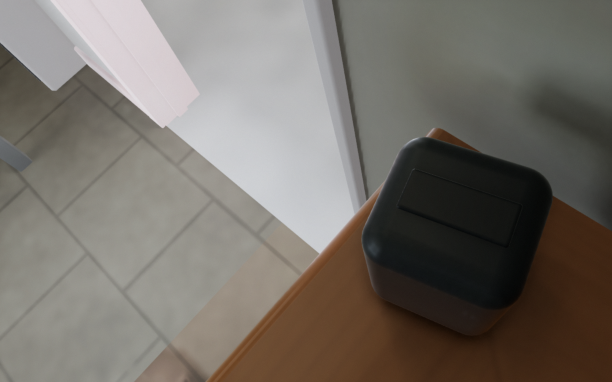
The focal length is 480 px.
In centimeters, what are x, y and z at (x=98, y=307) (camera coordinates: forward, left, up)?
(114.1, 49.3, -27.7)

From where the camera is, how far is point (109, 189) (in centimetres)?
127.8

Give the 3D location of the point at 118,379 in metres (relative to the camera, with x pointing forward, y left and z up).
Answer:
(1.059, 0.412, -0.417)

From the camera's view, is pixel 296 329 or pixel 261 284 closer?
pixel 296 329

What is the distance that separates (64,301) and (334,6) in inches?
44.87

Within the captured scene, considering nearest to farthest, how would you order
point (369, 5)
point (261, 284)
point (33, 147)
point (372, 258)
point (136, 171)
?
point (372, 258) < point (369, 5) < point (261, 284) < point (136, 171) < point (33, 147)

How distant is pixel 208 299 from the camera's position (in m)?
1.100

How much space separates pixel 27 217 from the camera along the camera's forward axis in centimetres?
129.0

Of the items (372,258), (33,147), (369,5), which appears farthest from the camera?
(33,147)

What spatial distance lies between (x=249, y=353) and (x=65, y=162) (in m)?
1.353

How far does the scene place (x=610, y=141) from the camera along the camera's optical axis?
198 millimetres

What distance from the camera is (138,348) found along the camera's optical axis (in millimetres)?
1081

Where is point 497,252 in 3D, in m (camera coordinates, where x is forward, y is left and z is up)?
(0.113, -0.045, -0.015)

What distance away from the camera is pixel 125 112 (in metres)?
1.382

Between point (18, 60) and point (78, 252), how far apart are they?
1.919 feet

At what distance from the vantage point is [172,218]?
1206 mm

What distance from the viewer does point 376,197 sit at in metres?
0.186

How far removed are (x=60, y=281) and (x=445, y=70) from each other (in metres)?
1.199

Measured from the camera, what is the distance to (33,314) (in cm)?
116.4

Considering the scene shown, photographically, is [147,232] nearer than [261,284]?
No

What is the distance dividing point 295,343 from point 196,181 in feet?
3.645

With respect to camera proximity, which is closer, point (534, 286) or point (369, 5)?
point (534, 286)

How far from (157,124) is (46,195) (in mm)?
355
